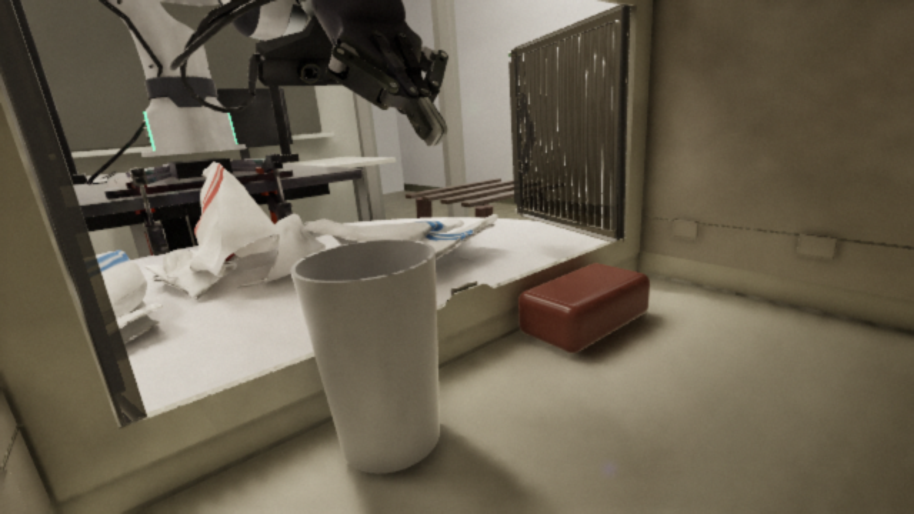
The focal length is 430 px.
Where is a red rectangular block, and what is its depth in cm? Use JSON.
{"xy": [594, 311], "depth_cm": 29.1}
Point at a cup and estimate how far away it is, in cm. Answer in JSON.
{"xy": [347, 310], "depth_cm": 17.2}
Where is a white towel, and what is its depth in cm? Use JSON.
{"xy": [239, 232], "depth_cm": 45.1}
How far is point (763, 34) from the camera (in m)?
0.311
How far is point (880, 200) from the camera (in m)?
0.284
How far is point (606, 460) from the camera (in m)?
0.202
